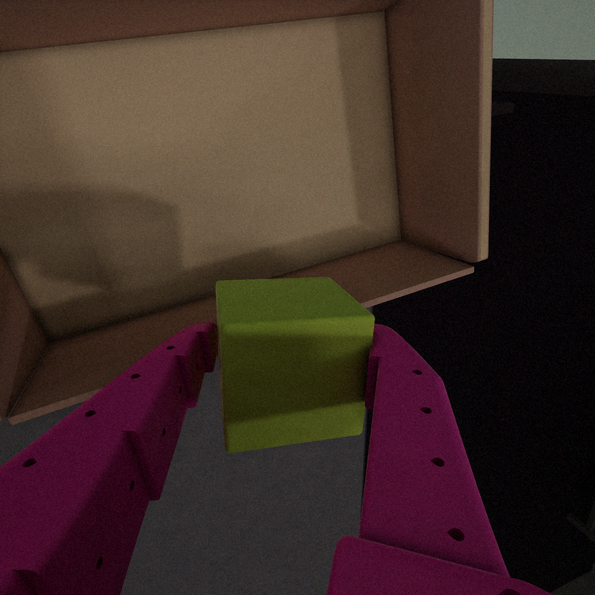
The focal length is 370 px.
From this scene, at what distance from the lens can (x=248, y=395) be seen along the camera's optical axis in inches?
2.88

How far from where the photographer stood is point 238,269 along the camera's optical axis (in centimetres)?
15.6

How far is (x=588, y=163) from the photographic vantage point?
48.61 inches

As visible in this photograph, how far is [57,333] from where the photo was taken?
0.14 m

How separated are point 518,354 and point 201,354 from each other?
1609 mm

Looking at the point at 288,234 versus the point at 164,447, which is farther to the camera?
the point at 288,234

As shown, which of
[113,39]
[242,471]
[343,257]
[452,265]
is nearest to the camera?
[113,39]

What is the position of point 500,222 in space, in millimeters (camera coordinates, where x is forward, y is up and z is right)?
(1183, 240, 654)

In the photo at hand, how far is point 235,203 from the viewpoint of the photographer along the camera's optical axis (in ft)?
0.48

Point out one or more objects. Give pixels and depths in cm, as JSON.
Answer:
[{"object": "green cube", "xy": [307, 369], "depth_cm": 7.4}]

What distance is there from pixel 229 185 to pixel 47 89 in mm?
64

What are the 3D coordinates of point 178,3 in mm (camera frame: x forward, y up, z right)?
(101, 81, -33)

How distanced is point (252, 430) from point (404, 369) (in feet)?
0.11

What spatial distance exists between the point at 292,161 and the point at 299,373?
0.10 metres

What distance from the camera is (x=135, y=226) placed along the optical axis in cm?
13.7

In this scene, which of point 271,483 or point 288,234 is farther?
point 271,483

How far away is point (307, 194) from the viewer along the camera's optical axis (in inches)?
6.17

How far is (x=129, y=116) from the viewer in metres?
0.13
